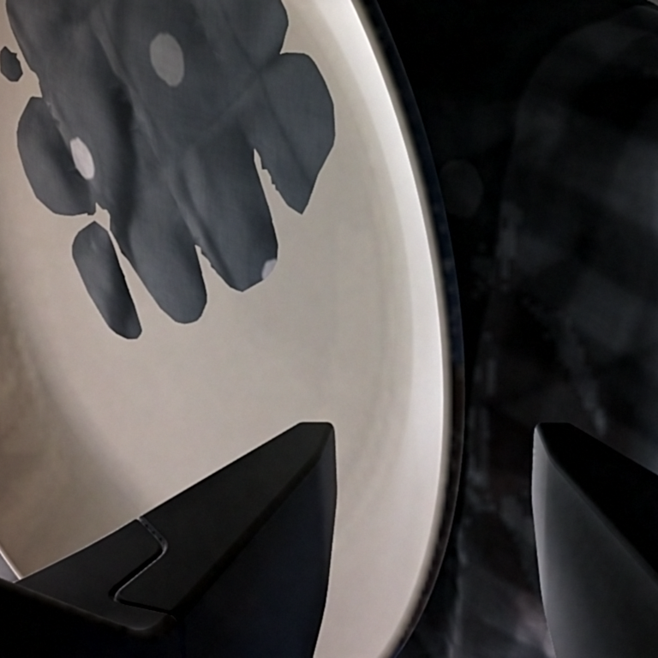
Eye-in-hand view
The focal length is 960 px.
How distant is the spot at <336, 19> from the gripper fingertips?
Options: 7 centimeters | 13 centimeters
7 centimeters
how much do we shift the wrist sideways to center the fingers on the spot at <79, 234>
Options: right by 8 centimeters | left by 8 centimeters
left by 8 centimeters
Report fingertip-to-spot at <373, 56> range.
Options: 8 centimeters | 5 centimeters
5 centimeters
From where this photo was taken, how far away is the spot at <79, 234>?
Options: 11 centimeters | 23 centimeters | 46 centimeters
23 centimeters
